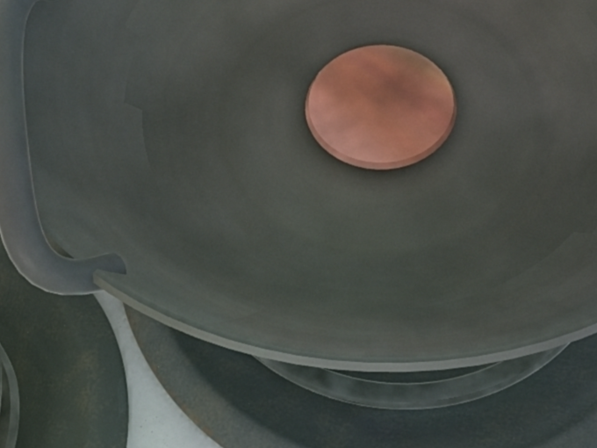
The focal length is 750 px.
Give the depth of the point at (255, 186) relative to the camera. In inches, please. Just the number.

11.7

How long would a straight line from the point at (404, 46) to the point at (291, 377) be? In inches, please. Just the number.

6.0

Next: depth of the point at (381, 91) minus depth of the point at (291, 377). In inches, please. Just the number.

1.6

Length of the straight line joining the reddish-brown disc seen at (384, 129) and the point at (542, 2)? In inches, please. Just the number.

3.6

How far does the point at (206, 275) sit from the point at (358, 161)? In inches, please. Just the number.

3.2

